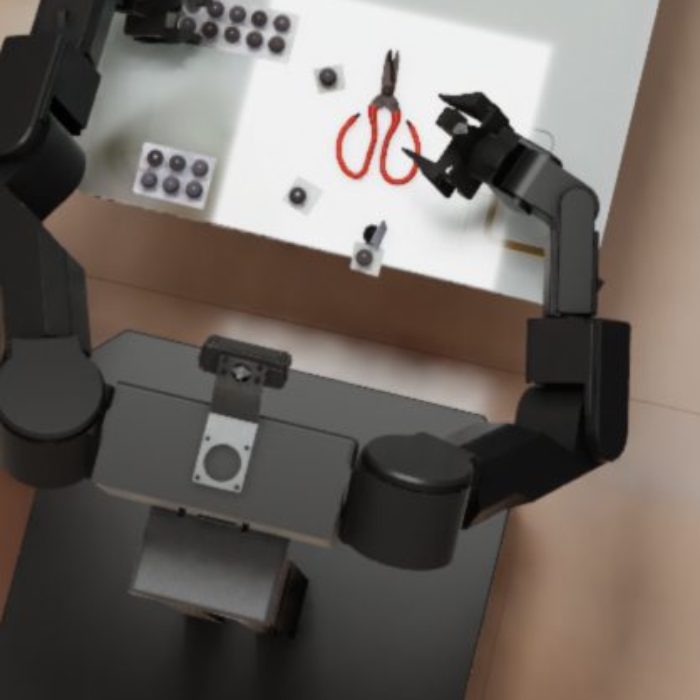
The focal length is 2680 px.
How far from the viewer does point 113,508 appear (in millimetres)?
3491

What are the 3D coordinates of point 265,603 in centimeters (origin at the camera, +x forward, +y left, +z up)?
(290.6, 9.2, -27.5)

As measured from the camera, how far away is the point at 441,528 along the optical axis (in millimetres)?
2812

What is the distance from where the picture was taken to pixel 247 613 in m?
2.90

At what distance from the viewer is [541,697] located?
3684mm

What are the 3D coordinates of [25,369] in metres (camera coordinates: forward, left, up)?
(2.853, 0.344, -0.020)

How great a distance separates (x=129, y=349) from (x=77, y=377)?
0.67 metres

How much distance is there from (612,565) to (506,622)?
0.17 metres

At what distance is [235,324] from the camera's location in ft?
12.39

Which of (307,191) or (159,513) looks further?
(307,191)

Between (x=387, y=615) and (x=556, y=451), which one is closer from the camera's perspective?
(x=556, y=451)

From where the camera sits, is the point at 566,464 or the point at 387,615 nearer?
the point at 566,464

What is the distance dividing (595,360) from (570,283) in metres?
0.10

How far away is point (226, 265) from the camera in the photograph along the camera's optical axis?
3791mm

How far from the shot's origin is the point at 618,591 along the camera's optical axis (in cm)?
370.1

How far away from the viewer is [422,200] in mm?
3366

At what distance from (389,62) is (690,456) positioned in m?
0.75

